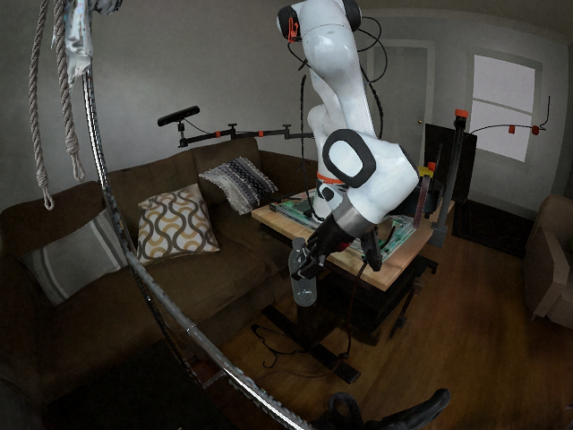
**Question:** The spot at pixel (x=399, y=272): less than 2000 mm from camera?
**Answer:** yep

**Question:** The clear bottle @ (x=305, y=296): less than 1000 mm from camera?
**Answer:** yep

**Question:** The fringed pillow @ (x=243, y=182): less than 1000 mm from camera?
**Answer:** nope

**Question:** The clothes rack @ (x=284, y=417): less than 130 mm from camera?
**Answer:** nope

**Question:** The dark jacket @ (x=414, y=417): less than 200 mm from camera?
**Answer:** nope

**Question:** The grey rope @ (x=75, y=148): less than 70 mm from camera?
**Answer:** nope

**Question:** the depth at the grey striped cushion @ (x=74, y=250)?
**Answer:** 905 mm

